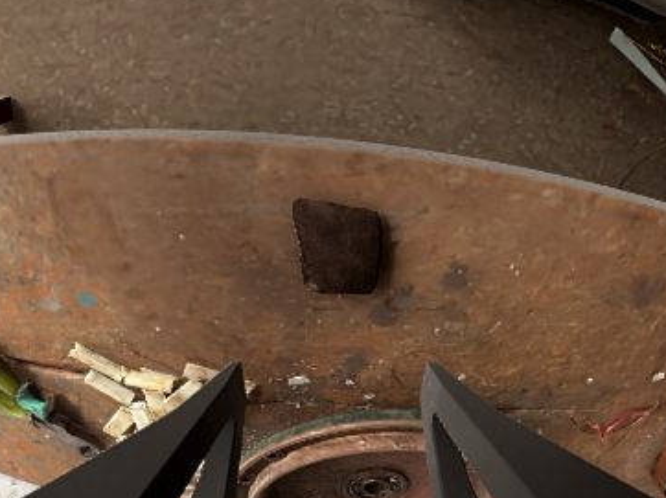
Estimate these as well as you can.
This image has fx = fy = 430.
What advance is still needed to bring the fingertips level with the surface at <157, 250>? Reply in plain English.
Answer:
Approx. 3 in.
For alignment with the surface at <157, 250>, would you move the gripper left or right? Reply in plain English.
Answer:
Left.
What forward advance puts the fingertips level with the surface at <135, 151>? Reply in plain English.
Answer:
About 3 in.
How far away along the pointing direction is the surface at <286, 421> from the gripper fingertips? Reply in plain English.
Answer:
It's 4 in.
